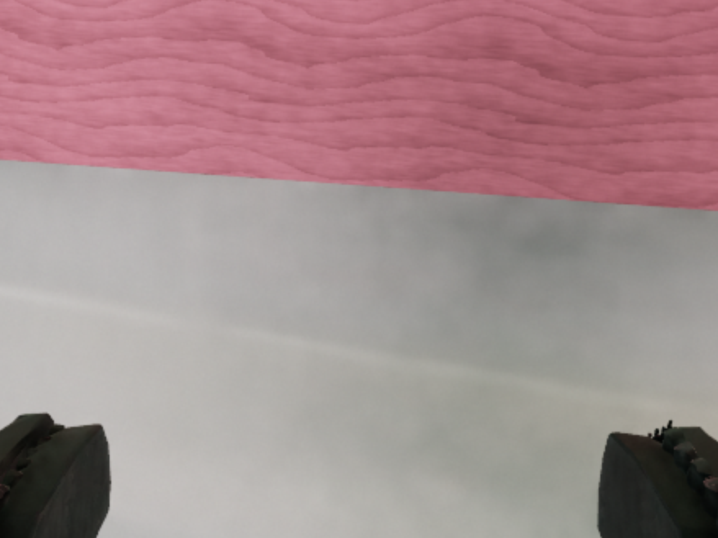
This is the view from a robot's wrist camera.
Please report the distance between the lens and the spot at (x=236, y=278). Answer: ~0.336 metres.
Let me know the depth of the spot at (x=417, y=226). Answer: ~0.316 metres.
is the spot at (x=251, y=357) nearer to camera compared to the spot at (x=208, y=62)
True or false? Answer: False.
